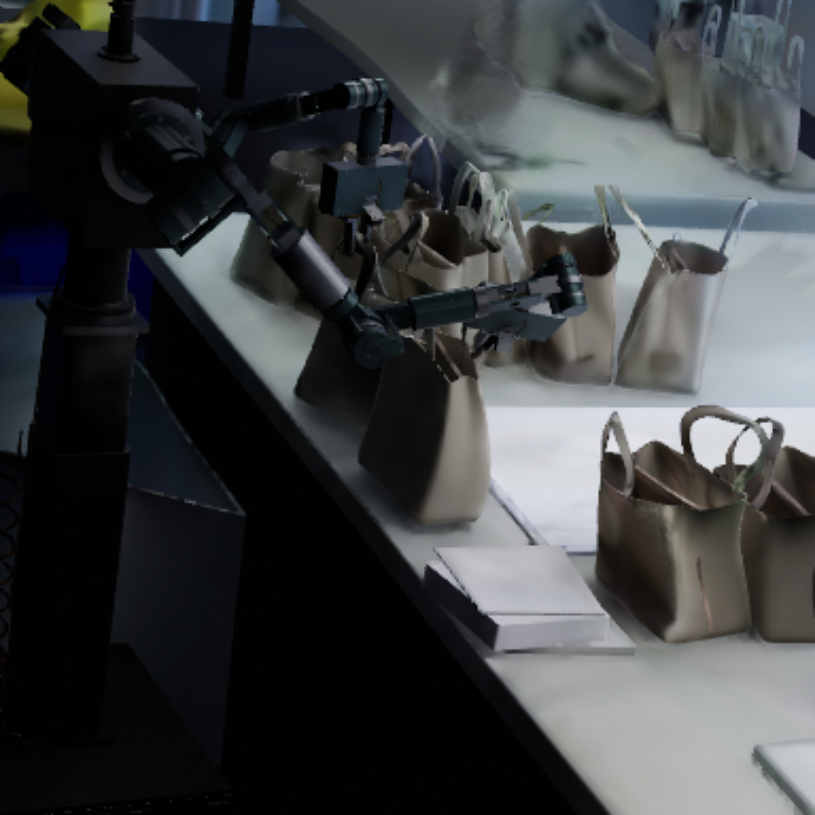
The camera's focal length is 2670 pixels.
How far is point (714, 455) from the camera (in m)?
4.939
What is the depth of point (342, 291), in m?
4.025
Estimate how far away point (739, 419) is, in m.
4.218
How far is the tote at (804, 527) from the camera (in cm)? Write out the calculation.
True span ≈ 31.4 cm
Edges: (804, 452), (804, 643)
Apparent span = 643 - 452 = 191 px
Distance from the camera = focal length · true span / apparent span = 2670 · 31.4 / 191 = 438.9 cm
